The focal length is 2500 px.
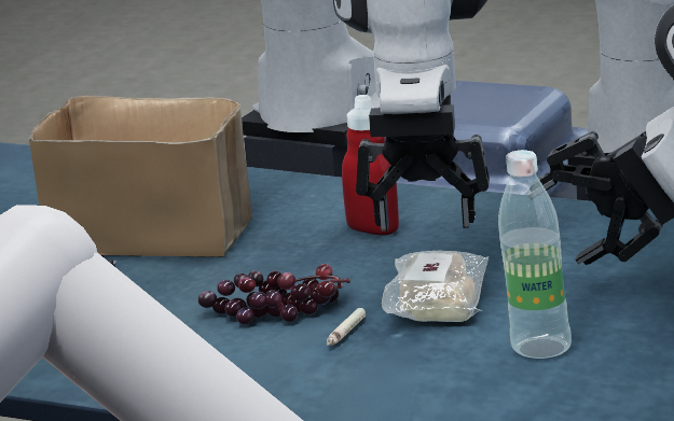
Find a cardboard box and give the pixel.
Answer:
(194, 165)

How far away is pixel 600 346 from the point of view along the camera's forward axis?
2.710 meters

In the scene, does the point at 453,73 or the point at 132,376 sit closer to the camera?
the point at 132,376

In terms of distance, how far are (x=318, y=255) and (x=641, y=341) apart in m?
0.475

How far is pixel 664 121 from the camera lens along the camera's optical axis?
271.9 centimetres

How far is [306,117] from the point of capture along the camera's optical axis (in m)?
3.403

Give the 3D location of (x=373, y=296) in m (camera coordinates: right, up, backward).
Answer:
(0.042, -0.100, -2.886)

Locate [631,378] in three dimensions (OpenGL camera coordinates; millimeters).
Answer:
(310, -177, -2630)

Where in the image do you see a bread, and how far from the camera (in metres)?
(453, 286), 2.787 metres

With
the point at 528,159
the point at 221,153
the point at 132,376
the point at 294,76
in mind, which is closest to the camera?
the point at 132,376

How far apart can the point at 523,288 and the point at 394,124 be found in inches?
8.85

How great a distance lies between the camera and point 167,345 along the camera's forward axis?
1.701 metres

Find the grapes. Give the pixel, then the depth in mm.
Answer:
(259, 304), 2825 mm

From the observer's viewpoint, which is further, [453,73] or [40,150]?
[40,150]

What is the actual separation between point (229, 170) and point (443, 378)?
0.504 m

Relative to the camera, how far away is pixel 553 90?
135.61 inches

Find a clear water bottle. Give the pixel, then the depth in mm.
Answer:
(534, 293), 2660 mm

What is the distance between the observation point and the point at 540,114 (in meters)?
3.375

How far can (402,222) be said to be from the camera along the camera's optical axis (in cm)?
310.0

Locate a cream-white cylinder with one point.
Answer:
(332, 338)

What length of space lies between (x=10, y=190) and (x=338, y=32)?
1.614ft

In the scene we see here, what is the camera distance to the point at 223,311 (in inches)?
112.67
